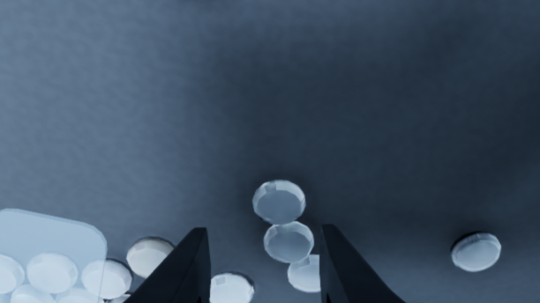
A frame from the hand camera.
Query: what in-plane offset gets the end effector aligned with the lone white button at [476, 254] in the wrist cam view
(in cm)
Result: Slide 5.7 cm right and 1.8 cm down.
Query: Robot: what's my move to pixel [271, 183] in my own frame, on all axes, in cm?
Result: You'd move 0.2 cm right, 0.5 cm up and 1.7 cm forward.
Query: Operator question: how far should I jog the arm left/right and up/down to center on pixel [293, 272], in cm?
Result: Slide 0.7 cm right and 2.5 cm down.
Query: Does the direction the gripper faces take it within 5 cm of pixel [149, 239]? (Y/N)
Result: Y
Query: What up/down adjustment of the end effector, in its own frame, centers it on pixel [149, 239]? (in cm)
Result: The TCP, moving up or down in gripper coordinates to center on pixel [149, 239], needs to go 1.4 cm down.
